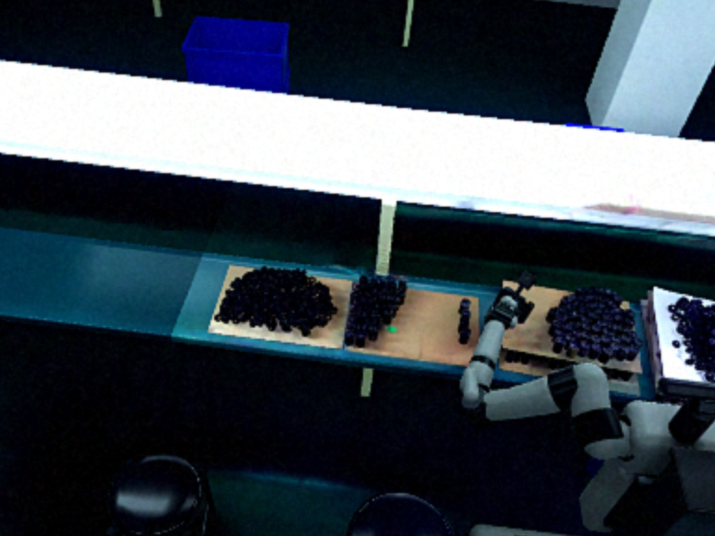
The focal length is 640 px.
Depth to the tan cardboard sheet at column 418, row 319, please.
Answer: 2.04 meters.
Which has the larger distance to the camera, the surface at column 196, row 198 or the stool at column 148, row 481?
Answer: The surface at column 196, row 198.
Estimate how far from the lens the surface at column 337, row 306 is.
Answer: 2.06 meters.
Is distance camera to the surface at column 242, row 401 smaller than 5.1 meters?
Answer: Yes.
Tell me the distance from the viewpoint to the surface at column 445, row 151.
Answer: 2.09 meters.
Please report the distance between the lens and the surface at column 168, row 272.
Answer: 2.12 meters.
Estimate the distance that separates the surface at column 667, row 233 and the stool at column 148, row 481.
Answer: 2.02 meters.
